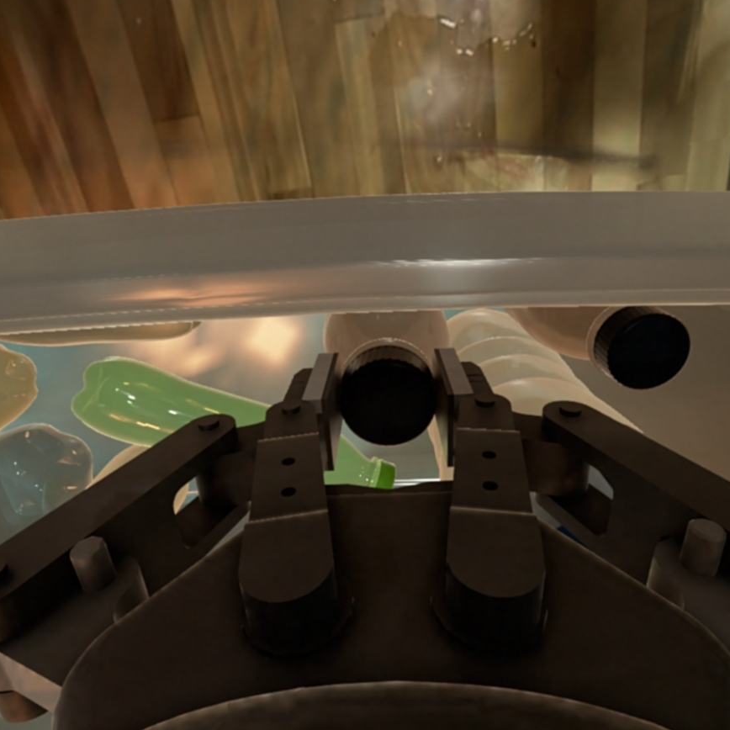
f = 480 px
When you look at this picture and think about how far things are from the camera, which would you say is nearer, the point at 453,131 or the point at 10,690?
point at 10,690
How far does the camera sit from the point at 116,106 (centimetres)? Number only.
39.6
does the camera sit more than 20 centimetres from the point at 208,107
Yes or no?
yes
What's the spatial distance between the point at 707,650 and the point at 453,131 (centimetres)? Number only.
41.2
